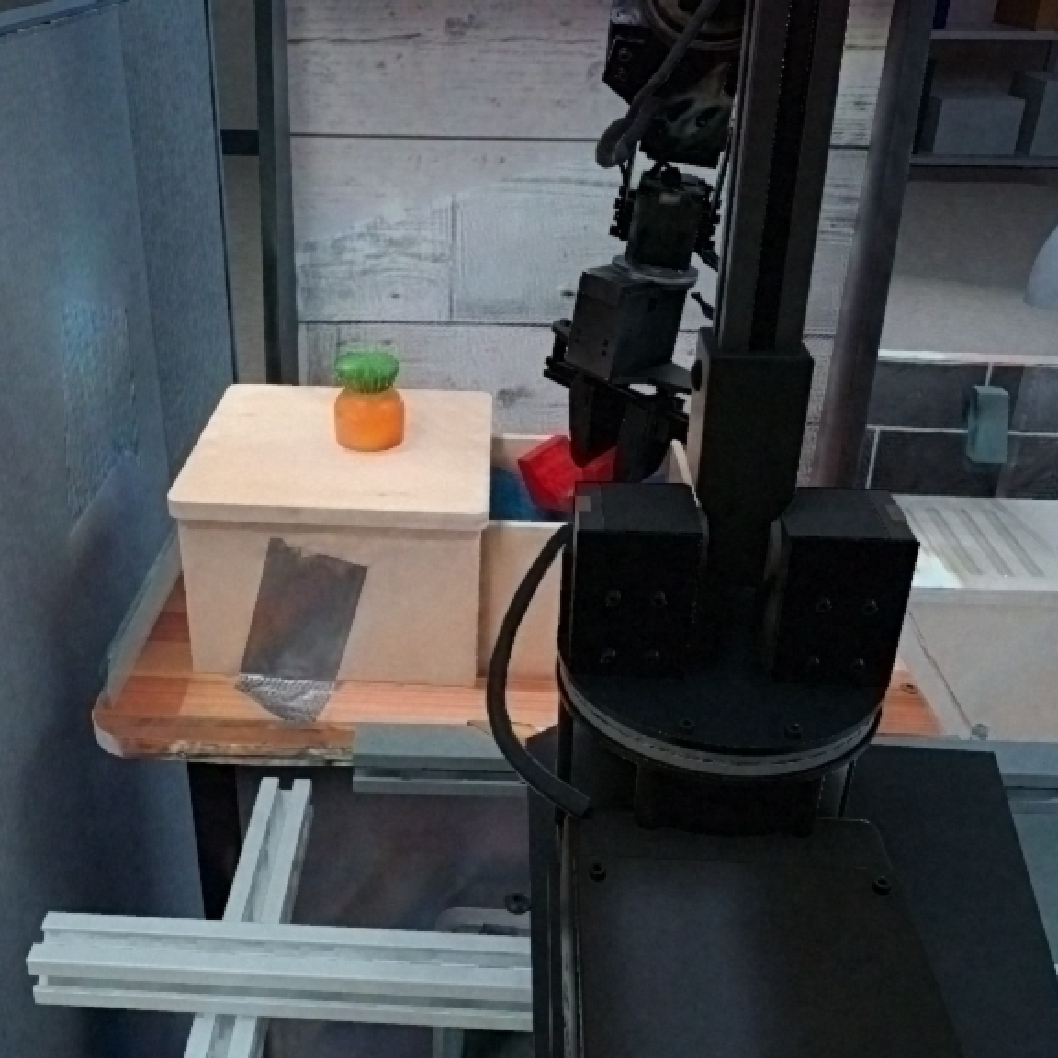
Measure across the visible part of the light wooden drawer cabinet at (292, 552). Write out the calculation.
Actual size ~ 14.3 cm
Endpoints: (180, 549), (479, 559)
Apparent size = sqrt((479 - 180)**2 + (559 - 549)**2) = 299 px
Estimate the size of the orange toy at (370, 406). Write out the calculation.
Actual size ~ 5.0 cm
Endpoints: (370, 351), (370, 451)
Apparent size = 451 - 351 = 100 px
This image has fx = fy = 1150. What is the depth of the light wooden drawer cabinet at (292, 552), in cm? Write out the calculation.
Depth = focal length * actual size / apparent size = 1150 * 14.3 / 299 = 55.0 cm
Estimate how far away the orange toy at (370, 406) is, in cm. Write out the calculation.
Depth = focal length * actual size / apparent size = 1150 * 5.0 / 100 = 57.5 cm
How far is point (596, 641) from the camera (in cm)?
32.5
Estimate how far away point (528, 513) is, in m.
0.63
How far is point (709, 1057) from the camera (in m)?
0.26
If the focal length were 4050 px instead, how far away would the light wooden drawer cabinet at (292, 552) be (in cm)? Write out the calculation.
Depth = focal length * actual size / apparent size = 4050 * 14.3 / 299 = 193.7 cm
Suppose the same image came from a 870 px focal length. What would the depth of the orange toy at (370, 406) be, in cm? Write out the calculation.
Depth = focal length * actual size / apparent size = 870 * 5.0 / 100 = 43.5 cm
